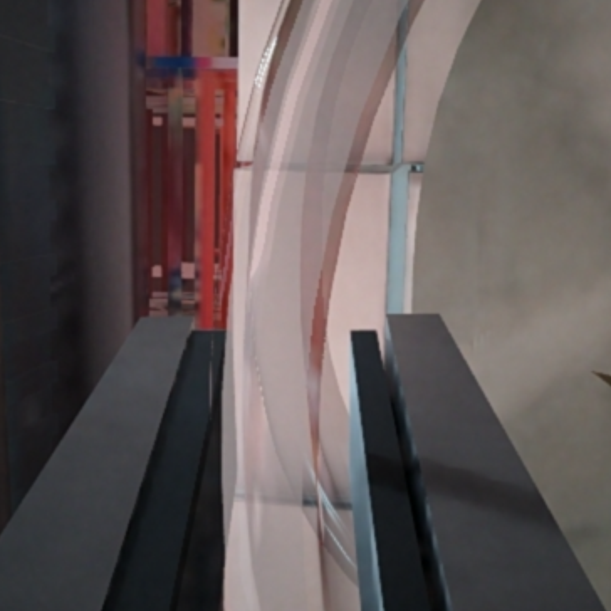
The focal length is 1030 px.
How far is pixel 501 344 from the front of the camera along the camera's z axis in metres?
0.093

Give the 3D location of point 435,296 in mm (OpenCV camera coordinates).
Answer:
(11, -1, 86)

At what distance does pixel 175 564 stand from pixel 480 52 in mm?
56

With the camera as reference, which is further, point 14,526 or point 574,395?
point 574,395

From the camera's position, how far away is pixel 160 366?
6.9 cm

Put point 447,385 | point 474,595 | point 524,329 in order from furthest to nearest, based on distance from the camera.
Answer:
point 524,329
point 447,385
point 474,595

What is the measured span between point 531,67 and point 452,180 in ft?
0.050

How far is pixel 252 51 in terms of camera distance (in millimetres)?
416

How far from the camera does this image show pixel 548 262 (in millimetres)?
96

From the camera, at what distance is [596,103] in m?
0.098

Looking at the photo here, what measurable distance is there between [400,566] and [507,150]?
0.053 metres

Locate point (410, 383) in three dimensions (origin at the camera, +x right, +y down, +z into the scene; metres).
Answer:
(0.007, 0.005, 0.065)

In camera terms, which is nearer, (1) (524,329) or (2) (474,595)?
(2) (474,595)

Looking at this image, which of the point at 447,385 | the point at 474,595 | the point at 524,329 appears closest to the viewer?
the point at 474,595

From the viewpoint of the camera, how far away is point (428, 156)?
8.5 centimetres

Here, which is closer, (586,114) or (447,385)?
(447,385)

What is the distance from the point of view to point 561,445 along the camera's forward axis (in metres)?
0.107

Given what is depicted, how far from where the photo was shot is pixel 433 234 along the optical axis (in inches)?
3.38

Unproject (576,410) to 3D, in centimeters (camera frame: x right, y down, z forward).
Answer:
(2.9, 1.1, 10.8)

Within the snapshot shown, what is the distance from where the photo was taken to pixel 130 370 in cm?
6.8

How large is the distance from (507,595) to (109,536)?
0.018 m

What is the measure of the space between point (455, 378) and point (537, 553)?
2.1cm

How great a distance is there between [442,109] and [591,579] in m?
0.053
